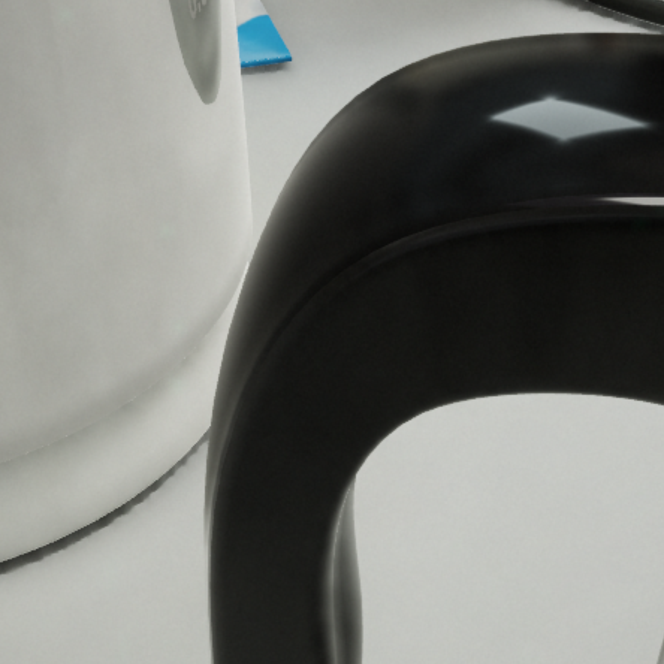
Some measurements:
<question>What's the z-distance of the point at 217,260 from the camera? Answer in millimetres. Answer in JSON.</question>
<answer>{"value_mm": 283}</answer>
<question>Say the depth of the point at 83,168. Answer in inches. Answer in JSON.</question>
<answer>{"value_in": 9.4}</answer>
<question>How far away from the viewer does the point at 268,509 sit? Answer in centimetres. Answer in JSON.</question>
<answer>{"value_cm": 12.2}</answer>
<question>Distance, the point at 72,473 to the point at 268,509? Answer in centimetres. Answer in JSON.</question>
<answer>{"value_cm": 15.8}</answer>
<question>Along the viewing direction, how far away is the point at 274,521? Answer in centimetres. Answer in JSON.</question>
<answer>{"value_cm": 12.3}</answer>
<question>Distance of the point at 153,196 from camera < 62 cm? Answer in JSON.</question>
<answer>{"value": true}</answer>
